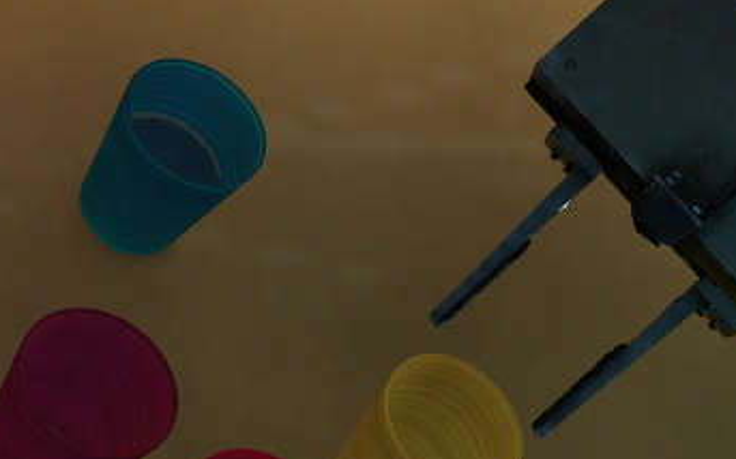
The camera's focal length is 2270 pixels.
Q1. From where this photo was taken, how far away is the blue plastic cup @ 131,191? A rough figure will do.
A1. About 4 feet.

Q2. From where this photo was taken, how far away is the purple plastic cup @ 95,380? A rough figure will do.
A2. About 3 feet.

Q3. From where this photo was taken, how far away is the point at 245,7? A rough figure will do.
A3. About 4 feet.

